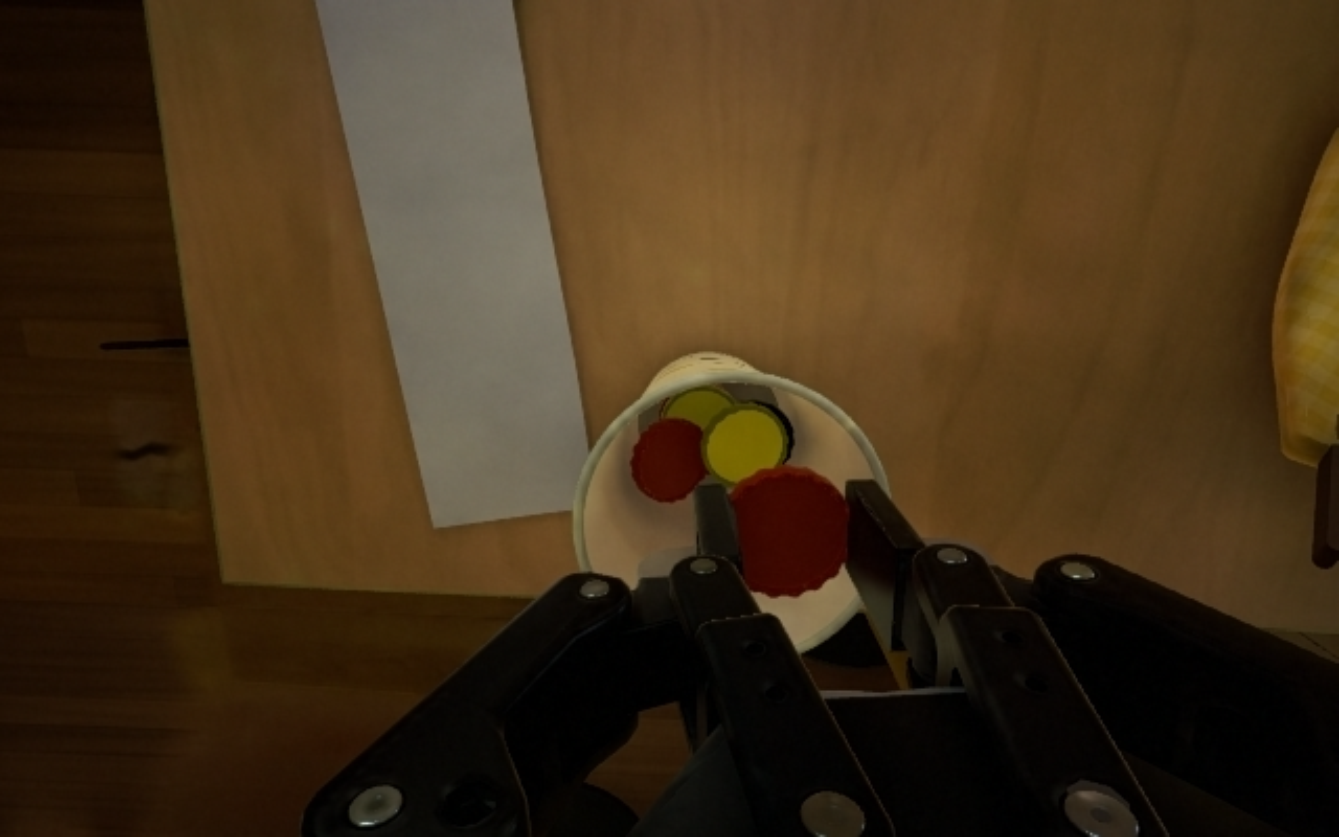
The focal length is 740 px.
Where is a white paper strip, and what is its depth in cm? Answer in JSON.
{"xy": [498, 270], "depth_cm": 29.2}
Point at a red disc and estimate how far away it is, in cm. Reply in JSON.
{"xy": [672, 473], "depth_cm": 26.8}
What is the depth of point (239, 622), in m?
1.175
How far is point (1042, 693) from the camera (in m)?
0.085
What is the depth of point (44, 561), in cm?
114.8
